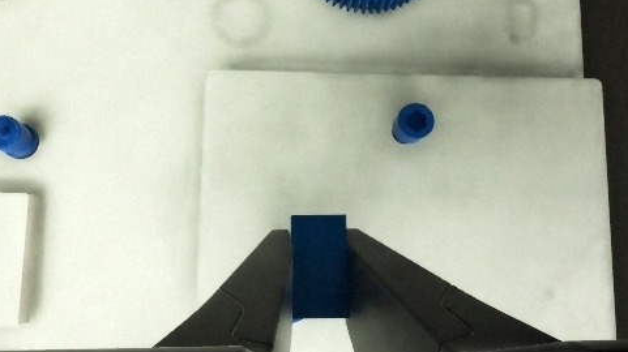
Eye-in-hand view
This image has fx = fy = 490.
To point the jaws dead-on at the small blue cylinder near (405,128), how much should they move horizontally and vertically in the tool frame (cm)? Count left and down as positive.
-3.9, -1.1
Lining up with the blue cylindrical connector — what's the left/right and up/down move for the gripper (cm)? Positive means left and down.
+10.5, -0.6
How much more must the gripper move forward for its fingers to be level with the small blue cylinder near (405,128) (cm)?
6.4
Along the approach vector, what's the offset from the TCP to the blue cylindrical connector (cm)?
7.7
